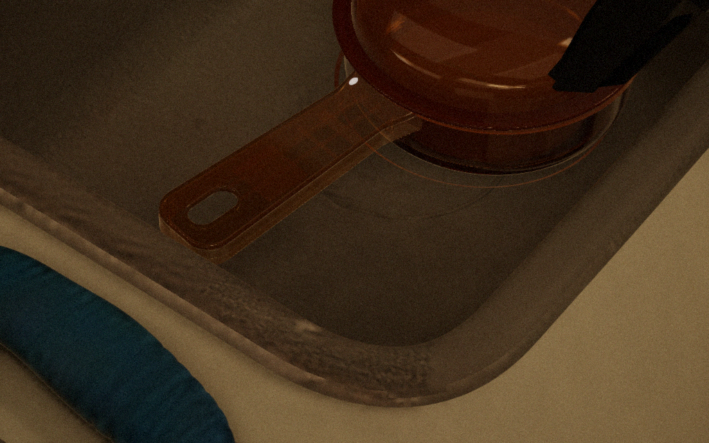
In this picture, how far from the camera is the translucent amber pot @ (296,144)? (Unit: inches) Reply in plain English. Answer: Approximately 22.0 inches.
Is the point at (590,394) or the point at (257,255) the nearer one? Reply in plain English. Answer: Closer: the point at (590,394)
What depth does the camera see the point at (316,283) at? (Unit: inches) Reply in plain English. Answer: I'd estimate 22.1 inches.
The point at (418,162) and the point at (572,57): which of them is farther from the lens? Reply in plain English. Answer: The more distant is the point at (418,162).
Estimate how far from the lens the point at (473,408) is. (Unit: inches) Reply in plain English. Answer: Approximately 18.1 inches.
